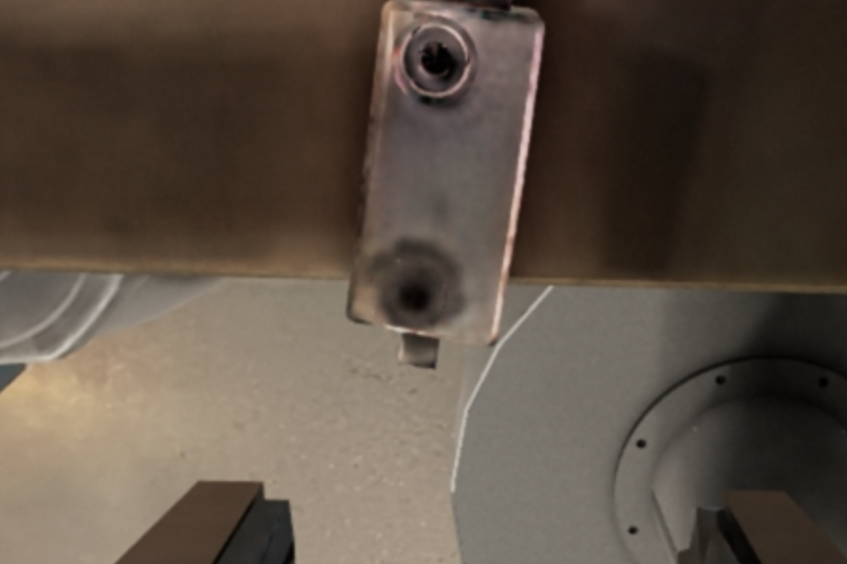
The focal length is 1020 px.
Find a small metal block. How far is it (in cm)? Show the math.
Location: (431, 188)
Edge pixels: (368, 126), (527, 148)
Span in pixels = √((527 - 368)² + (148 - 126)²) = 161 px
True span ≈ 1.9 cm
Distance = focal length · true span / span in pixels = 1020 · 1.9 / 161 = 12.0 cm
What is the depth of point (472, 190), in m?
0.122
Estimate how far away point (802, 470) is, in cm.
75.3
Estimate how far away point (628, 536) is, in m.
0.923
